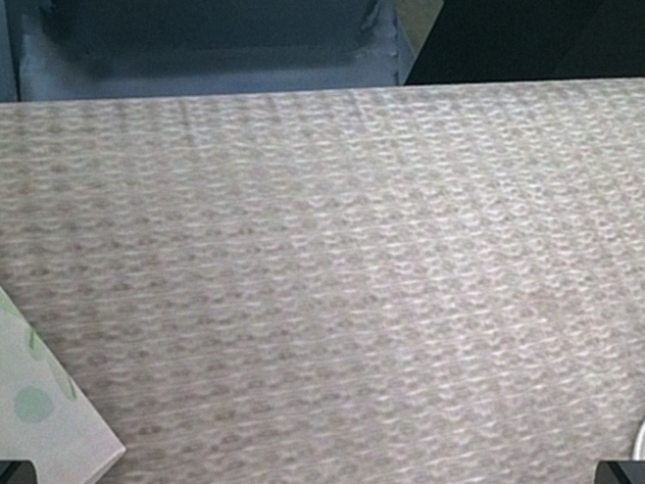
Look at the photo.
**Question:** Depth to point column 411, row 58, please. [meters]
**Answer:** 0.861

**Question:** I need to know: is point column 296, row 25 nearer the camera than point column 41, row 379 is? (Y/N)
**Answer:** N

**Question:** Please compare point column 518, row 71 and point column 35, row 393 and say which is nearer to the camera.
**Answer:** point column 35, row 393

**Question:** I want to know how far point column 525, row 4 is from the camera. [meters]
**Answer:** 0.547

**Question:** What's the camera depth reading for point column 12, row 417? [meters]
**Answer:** 0.181

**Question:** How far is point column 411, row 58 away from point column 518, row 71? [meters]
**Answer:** 0.314

